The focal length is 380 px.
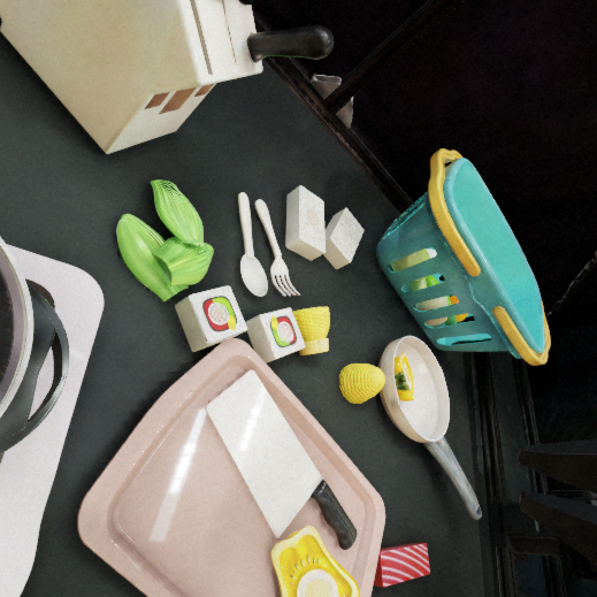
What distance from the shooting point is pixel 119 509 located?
8.18 inches

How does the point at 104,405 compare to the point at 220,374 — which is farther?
the point at 220,374

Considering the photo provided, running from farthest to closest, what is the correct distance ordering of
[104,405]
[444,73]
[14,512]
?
[444,73] → [104,405] → [14,512]

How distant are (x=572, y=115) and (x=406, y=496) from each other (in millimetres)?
499

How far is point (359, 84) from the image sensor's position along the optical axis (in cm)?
47.6

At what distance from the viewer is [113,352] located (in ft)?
0.776

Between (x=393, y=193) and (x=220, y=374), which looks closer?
(x=220, y=374)

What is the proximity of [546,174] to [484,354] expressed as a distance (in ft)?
0.940

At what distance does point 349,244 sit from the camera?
1.398 feet

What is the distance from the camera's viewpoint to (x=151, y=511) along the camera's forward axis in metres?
0.218

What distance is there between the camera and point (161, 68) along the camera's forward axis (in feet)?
0.724

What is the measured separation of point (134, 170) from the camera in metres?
0.292

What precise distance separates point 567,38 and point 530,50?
3.6 cm

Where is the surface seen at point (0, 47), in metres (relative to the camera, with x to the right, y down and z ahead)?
(-0.188, -0.159, 0.255)

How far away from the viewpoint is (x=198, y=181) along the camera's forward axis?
13.09 inches

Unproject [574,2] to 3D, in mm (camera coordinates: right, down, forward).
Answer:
(287, -307, 390)

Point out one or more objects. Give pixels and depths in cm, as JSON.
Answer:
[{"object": "white toy knife", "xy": [250, 444], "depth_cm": 27.0}, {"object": "teal basket", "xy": [499, 268], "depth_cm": 55.7}, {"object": "green toy vegetable", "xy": [186, 219], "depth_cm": 27.6}, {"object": "white knife block", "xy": [154, 56], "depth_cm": 21.9}]

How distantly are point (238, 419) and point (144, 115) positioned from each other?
0.694 ft
